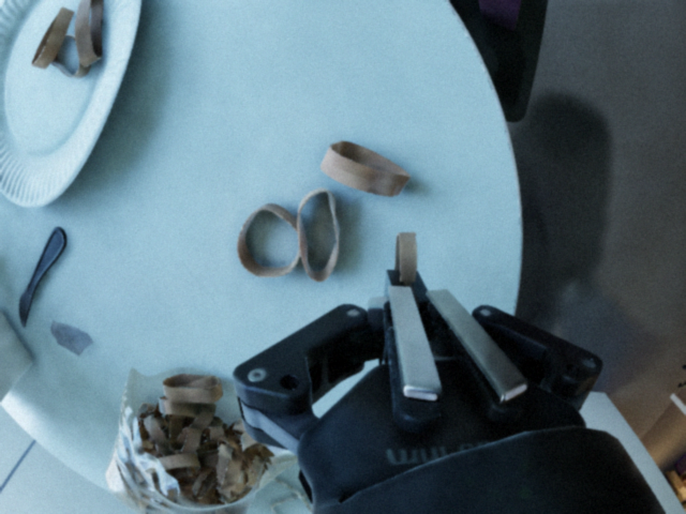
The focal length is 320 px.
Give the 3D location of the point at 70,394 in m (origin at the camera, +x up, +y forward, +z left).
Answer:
(-0.174, 0.274, 0.345)

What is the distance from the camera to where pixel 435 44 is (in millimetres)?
150

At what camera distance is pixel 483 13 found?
0.264 m

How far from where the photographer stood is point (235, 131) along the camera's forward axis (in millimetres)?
171

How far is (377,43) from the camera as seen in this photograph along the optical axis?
0.498ft

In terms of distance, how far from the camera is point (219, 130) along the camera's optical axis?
0.171m

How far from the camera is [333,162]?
151mm

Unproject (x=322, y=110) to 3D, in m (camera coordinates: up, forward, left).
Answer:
(0.082, 0.167, 0.012)

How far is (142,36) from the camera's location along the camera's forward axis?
14.4cm

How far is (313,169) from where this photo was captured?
18.0 centimetres

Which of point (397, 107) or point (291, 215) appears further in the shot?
point (291, 215)

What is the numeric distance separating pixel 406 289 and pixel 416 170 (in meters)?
0.087

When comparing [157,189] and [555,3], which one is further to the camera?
[555,3]

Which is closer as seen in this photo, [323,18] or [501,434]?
[501,434]

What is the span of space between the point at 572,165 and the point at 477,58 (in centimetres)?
147.5

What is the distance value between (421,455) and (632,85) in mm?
1999
